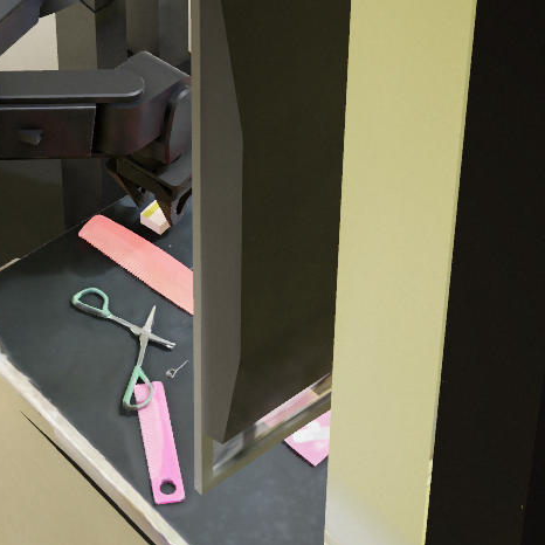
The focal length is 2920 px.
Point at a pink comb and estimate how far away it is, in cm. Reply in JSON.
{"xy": [164, 443], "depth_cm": 283.2}
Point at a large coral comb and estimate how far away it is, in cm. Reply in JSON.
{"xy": [131, 250], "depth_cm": 299.2}
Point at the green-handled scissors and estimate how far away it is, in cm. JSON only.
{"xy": [105, 314], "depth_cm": 293.4}
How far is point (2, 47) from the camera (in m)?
2.936
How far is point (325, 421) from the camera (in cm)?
284.6
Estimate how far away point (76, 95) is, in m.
2.788
